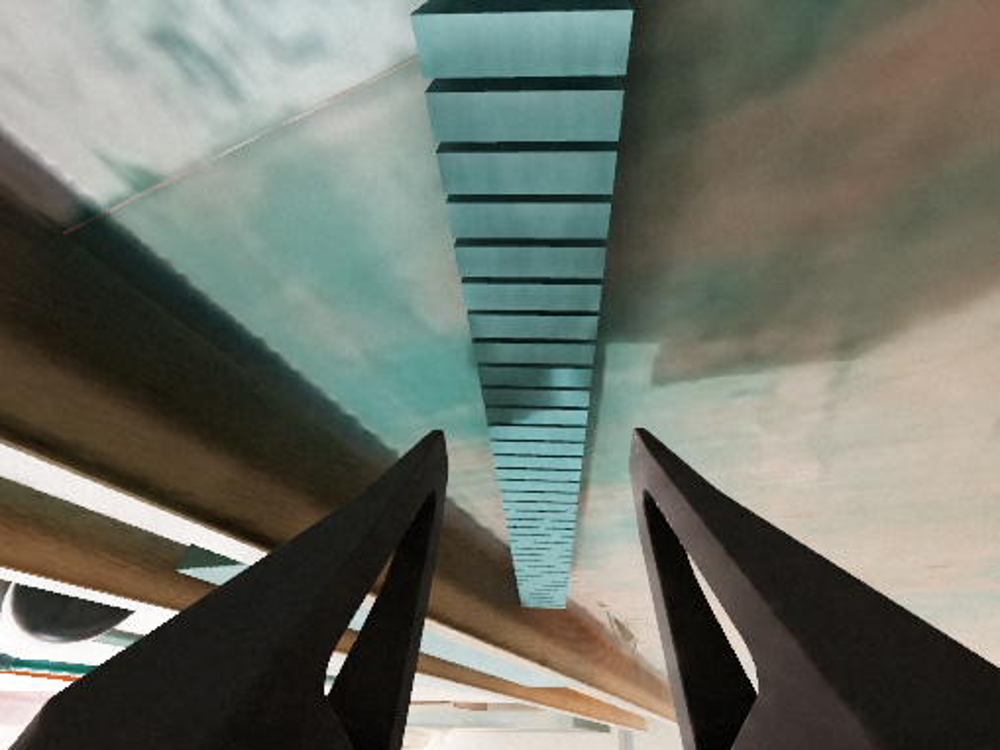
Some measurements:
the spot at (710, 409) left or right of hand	right
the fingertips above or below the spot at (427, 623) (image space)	above
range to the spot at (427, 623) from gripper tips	13 cm
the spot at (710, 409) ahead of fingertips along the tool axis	2 cm
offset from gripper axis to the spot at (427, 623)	left 5 cm, down 12 cm
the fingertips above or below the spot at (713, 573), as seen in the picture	above
